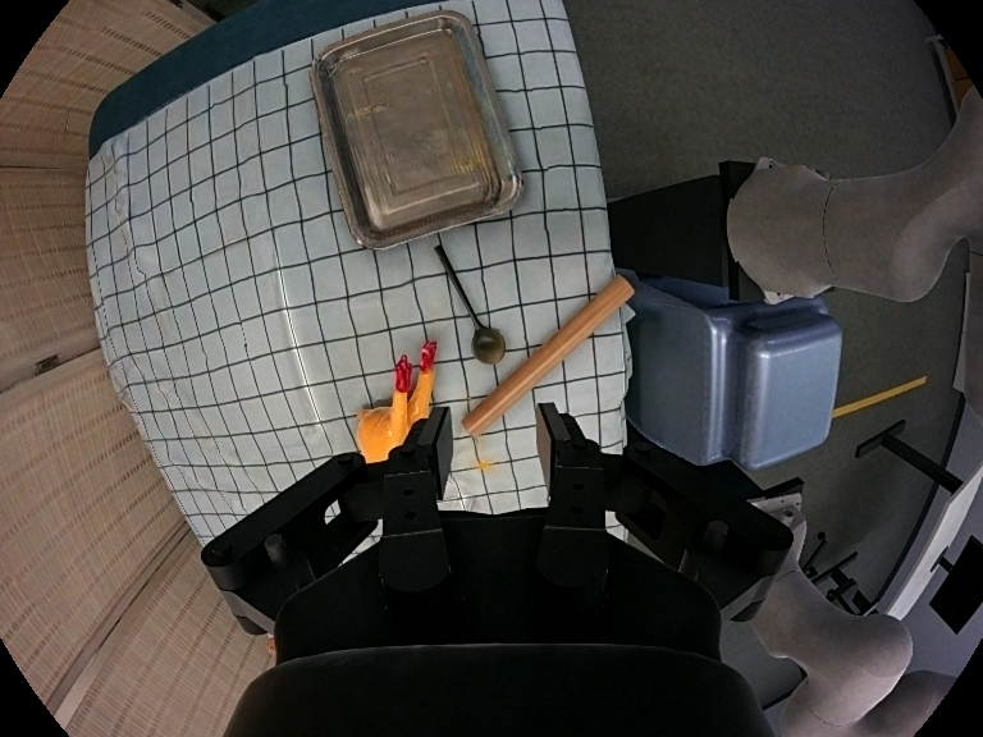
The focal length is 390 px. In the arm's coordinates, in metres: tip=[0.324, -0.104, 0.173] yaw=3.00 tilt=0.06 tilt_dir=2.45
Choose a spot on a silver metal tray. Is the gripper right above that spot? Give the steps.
Silver metal tray: at (467, 154)
Where the gripper would land: (479, 317)
Error right in the image ≈ -0.003 m
Error up in the image ≈ 0.173 m
Image right, in the arm's axes = (cos(yaw), sin(yaw)) = (cos(3.00), sin(3.00)) = (-0.990, 0.141)
Image up, in the arm's axes = (-sin(yaw), cos(yaw)) = (-0.141, -0.990)
Move = error right × image right + error up × image up = -0.003 × (-0.990, 0.141) + 0.173 × (-0.141, -0.990) = (-0.021, -0.172) m
New position = tip + move = (0.324, -0.104) + (-0.021, -0.172) = (0.303, -0.276) m
Distance to move = √((-0.021)² + (-0.172)²) = 0.173 m
Lined up (within 0.02 m)? 0.173 ≥ 0.02, so no
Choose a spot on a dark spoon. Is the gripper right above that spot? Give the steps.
Dark spoon: at (490, 349)
Where the gripper would land: (479, 317)
Error right in the image ≈ 0.010 m
Error up in the image ≈ -0.036 m
Image right, in the arm's axes = (cos(yaw), sin(yaw)) = (cos(3.00), sin(3.00)) = (-0.990, 0.141)
Image up, in the arm's axes = (-sin(yaw), cos(yaw)) = (-0.141, -0.990)
Move = error right × image right + error up × image up = 0.010 × (-0.990, 0.141) + (-0.036) × (-0.141, -0.990) = (-0.005, 0.037) m
New position = tip + move = (0.324, -0.104) + (-0.005, 0.037) = (0.319, -0.067) m
Distance to move = √((-0.005)² + 0.037²) = 0.037 m
Lined up (within 0.02 m)? 0.037 ≥ 0.02, so no
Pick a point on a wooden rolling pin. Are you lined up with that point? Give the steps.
Wooden rolling pin: at (490, 407)
Where the gripper would land: (479, 317)
Error right in the image ≈ 0.006 m
Error up in the image ≈ -0.095 m
Image right, in the arm's axes = (cos(yaw), sin(yaw)) = (cos(3.00), sin(3.00)) = (-0.990, 0.141)
Image up, in the arm's axes = (-sin(yaw), cos(yaw)) = (-0.141, -0.990)
Move = error right × image right + error up × image up = 0.006 × (-0.990, 0.141) + (-0.095) × (-0.141, -0.990) = (0.007, 0.095) m
New position = tip + move = (0.324, -0.104) + (0.007, 0.095) = (0.331, -0.009) m
Distance to move = √(0.007² + 0.095²) = 0.095 m
Lined up (within 0.02 m)? 0.095 ≥ 0.02, so no
